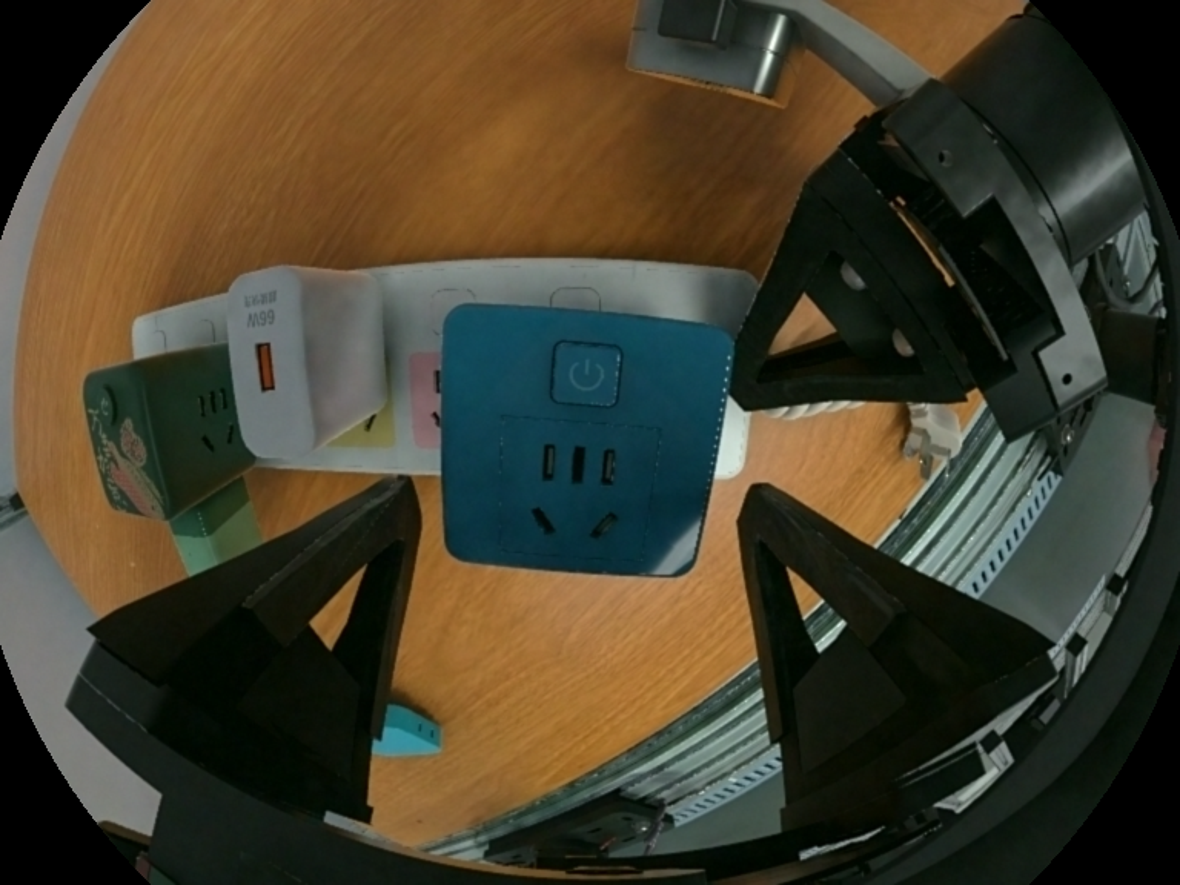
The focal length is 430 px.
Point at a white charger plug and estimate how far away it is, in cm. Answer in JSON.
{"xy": [292, 324], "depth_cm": 8.6}
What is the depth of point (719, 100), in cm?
13.9
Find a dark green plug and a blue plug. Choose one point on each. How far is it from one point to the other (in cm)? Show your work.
Dark green plug: pixel (155, 434), depth ≈ 8.9 cm
Blue plug: pixel (623, 466), depth ≈ 9.1 cm
Offset across the image ≈ 14.9 cm
Depth offset = 9.1 - 8.9 = 0.2 cm
Total distance = √(offset across the image² + depth offset²) = √(14.9² + 0.2²) = 14.9 cm
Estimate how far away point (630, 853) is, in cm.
32.1
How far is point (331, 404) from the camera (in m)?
0.103
